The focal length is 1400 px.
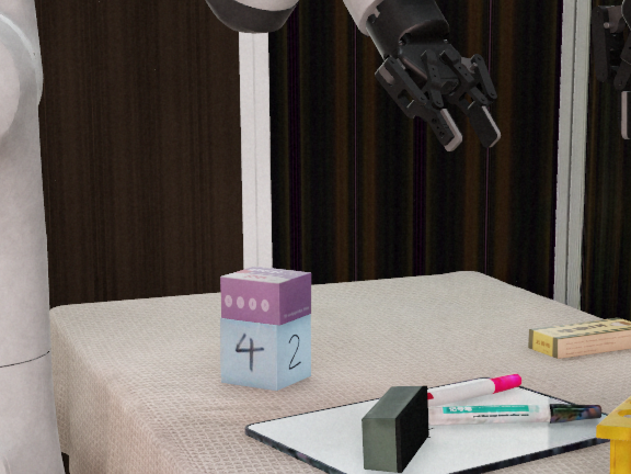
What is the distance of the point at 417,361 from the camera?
154.9 centimetres

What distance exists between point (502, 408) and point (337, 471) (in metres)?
0.198

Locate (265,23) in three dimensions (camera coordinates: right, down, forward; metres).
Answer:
(-0.051, -0.220, 1.447)

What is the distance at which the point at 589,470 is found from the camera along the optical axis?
46.19 inches

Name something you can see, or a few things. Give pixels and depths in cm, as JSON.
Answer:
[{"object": "eraser", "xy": [388, 421], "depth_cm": 114.8}, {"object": "purple box", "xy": [286, 295], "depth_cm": 143.0}, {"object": "light blue cube", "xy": [279, 352], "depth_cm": 143.5}]

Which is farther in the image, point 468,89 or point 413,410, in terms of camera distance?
point 468,89

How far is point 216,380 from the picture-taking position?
148.2cm

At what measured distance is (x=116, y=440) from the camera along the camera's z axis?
4.751ft

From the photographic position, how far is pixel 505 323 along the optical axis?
173.5 cm

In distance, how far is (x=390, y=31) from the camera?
4.598 ft

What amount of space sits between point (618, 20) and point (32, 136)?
47.0 cm

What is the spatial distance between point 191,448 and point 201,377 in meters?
0.245

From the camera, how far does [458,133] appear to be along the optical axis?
4.452 ft

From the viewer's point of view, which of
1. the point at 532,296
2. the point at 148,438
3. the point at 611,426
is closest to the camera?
the point at 611,426

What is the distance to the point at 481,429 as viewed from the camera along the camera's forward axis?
1272 millimetres

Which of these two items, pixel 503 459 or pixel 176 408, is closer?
pixel 503 459

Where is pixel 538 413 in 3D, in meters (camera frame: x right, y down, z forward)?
(0.204, 0.161, 1.280)

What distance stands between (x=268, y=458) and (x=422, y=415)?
139 millimetres
